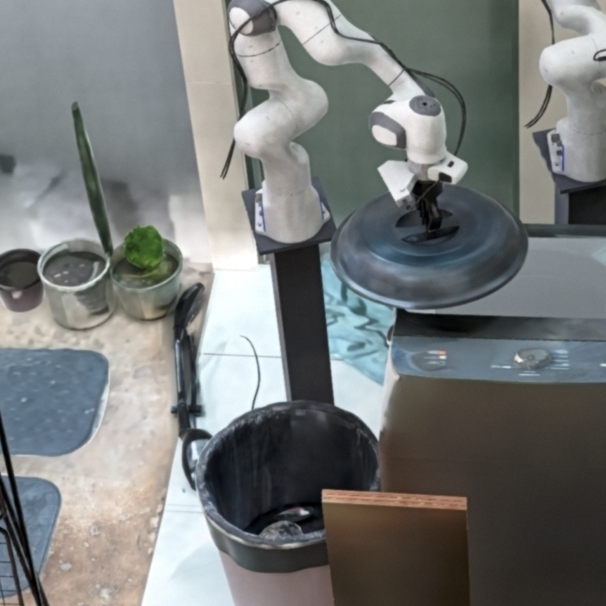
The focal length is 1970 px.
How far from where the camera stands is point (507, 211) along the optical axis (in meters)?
4.591

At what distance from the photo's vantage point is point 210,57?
18.296 ft

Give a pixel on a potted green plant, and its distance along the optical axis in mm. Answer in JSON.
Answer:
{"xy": [144, 248], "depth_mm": 5901}

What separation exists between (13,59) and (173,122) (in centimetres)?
50.1

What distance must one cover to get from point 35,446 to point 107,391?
28.2cm

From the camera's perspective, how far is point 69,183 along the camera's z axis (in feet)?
19.880

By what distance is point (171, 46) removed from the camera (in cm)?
562.6

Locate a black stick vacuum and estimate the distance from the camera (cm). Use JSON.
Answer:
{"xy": [189, 303], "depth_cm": 601.0}

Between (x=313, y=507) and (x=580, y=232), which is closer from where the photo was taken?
(x=580, y=232)

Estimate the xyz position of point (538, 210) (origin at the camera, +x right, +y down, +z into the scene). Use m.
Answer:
(0.694, -0.273, 5.815)

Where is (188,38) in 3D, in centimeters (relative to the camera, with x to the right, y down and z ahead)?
(-32.4, -74.6, 554.0)

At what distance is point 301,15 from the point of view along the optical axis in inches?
169.26

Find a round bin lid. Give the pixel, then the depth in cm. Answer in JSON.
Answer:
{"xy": [477, 259], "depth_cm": 438.3}

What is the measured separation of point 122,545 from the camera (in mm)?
5427

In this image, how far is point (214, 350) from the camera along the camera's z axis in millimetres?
5921

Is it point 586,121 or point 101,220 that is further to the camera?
point 101,220

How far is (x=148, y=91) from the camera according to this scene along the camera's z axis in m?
5.756

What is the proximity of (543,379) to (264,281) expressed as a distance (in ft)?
6.555

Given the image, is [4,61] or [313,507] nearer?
[313,507]

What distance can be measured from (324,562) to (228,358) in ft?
4.077
